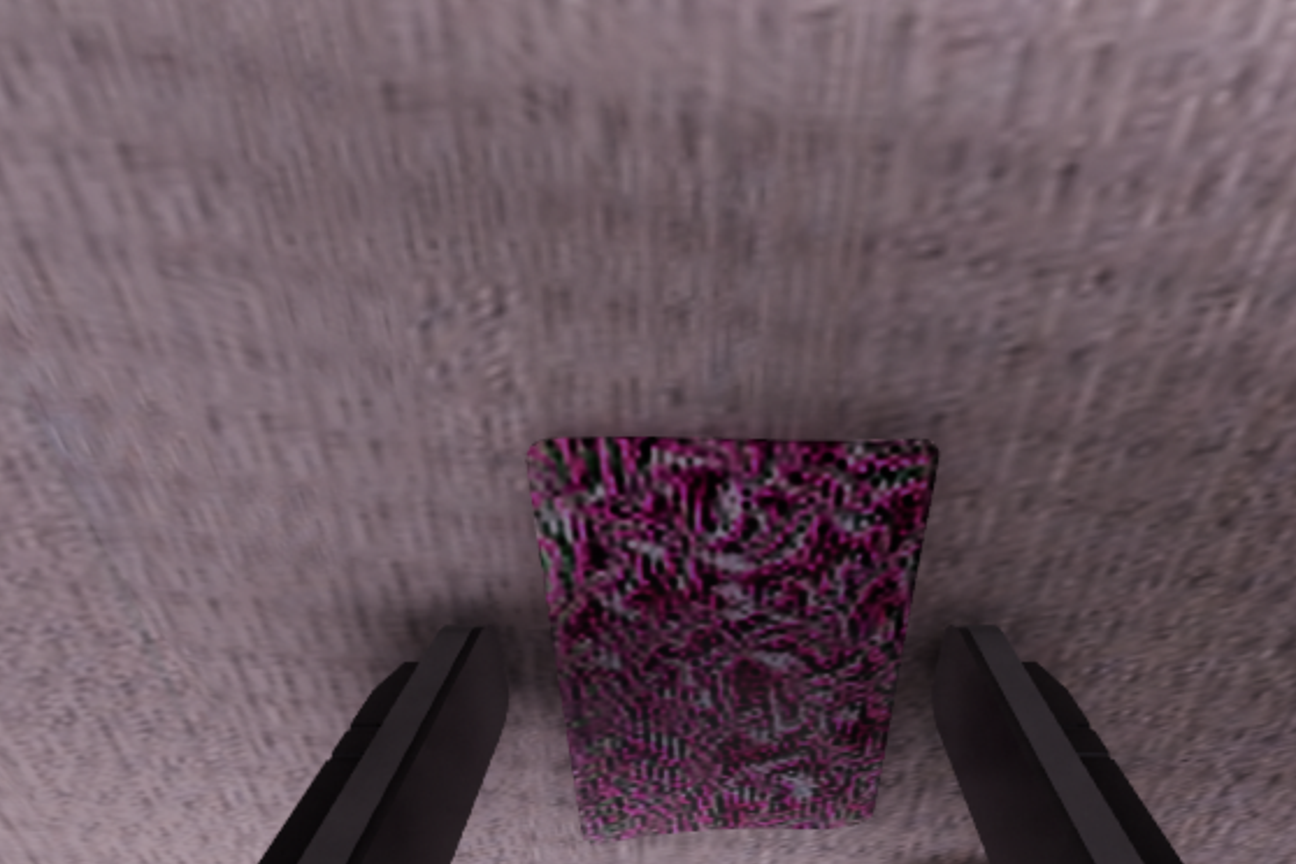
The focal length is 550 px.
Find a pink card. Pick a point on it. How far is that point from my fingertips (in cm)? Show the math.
Where the fingertips would meet: pixel (720, 657), depth: about 9.6 cm
Pink card: pixel (774, 681), depth: about 9.4 cm
Forward = object depth - fingertip depth = 9.4 - 9.6 = -0.2 cm
Right of the fingertips: about 0.9 cm
Down from the fingertips: about 0.4 cm
Total distance = sqrt(forward^2 + right^2 + down^2) = sqrt((-0.2)^2 + 0.9^2 + 0.4^2) = 1.0 cm
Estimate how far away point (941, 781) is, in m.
0.110
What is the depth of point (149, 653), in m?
0.097
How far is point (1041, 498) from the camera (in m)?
0.083
